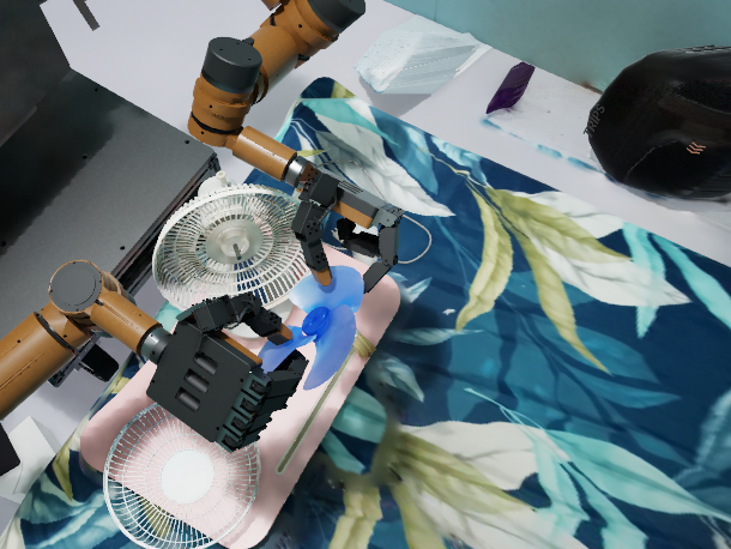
Input: I want to know how far the white angular block at (386,70) is from the camera. (Unit: meters)
Output: 1.97 m.
Input: I want to know how far the electric fan at (233,254) is from the camera. (Unit: meters)
Output: 1.35 m.
Input: I want to know how far the dark purple slab at (507,90) is from the camera. (Unit: meters)
Output: 2.10 m.
Input: I want to know how far the point at (203,348) is from the camera. (Unit: meters)
Output: 1.02 m.
